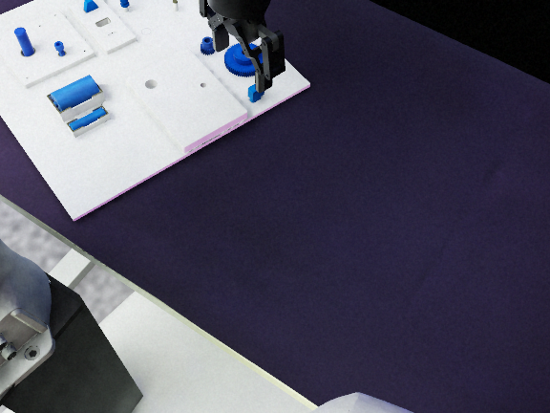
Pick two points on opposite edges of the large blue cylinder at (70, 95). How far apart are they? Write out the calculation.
Real size: about 6.2 cm
Opposite edges: (54, 104), (96, 83)
Size in the image = sqrt((96 - 54)^2 + (104 - 83)^2) = 47 px
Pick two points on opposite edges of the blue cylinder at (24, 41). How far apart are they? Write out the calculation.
Real size: about 4.1 cm
Opposite edges: (18, 27), (30, 55)
Size in the image = sqrt((30 - 18)^2 + (55 - 27)^2) = 30 px
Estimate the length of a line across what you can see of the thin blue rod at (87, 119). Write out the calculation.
Real size: about 5.0 cm
Opposite edges: (71, 128), (104, 111)
Size in the image = sqrt((104 - 71)^2 + (128 - 111)^2) = 37 px
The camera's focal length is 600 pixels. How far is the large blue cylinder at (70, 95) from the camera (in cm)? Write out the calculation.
Distance from the camera = focal length * real size / size in the image = 600 * 6.2 / 47 = 79.1 cm
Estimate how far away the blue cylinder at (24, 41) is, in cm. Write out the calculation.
Distance from the camera = focal length * real size / size in the image = 600 * 4.1 / 30 = 82.0 cm
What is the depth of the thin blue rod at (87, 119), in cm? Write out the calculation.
Distance from the camera = focal length * real size / size in the image = 600 * 5.0 / 37 = 81.1 cm
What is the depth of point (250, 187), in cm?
79.0
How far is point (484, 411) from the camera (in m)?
0.658
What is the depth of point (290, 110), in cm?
85.9
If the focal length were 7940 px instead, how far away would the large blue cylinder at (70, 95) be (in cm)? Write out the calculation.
Distance from the camera = focal length * real size / size in the image = 7940 * 6.2 / 47 = 1047.4 cm
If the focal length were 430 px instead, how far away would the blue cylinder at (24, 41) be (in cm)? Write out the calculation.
Distance from the camera = focal length * real size / size in the image = 430 * 4.1 / 30 = 58.8 cm
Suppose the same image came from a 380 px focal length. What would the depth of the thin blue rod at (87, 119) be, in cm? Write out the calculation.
Distance from the camera = focal length * real size / size in the image = 380 * 5.0 / 37 = 51.4 cm
